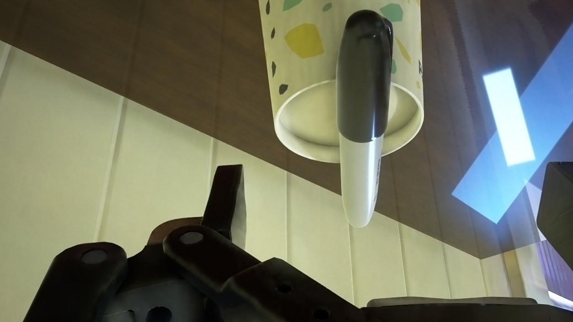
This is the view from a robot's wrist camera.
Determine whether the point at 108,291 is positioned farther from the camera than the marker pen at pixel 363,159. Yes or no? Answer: no
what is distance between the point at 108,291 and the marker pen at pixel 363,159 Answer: 126 millimeters
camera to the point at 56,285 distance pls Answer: 100 millimeters
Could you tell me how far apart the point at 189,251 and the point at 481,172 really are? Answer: 412 millimeters
